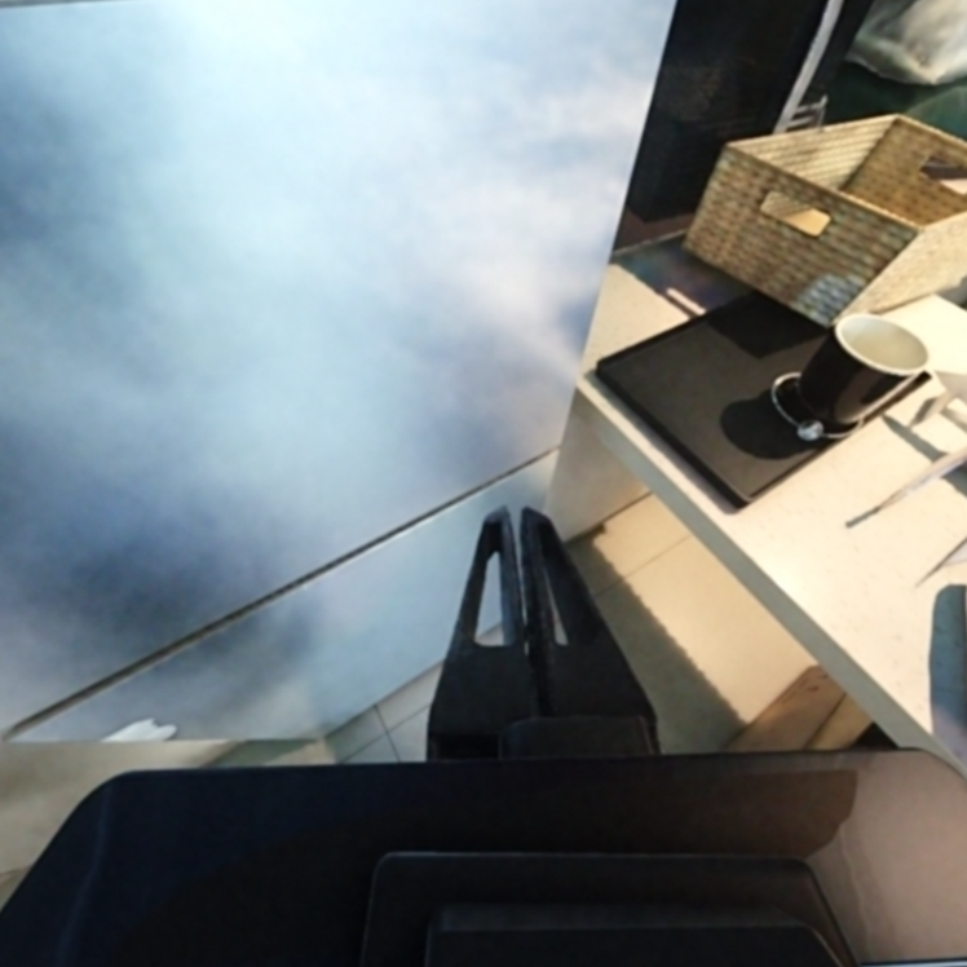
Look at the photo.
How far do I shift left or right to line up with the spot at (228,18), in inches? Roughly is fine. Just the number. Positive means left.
+4
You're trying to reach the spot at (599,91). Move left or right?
right
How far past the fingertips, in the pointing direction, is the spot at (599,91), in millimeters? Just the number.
215
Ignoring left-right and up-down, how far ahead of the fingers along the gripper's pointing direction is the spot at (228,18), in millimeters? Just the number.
116
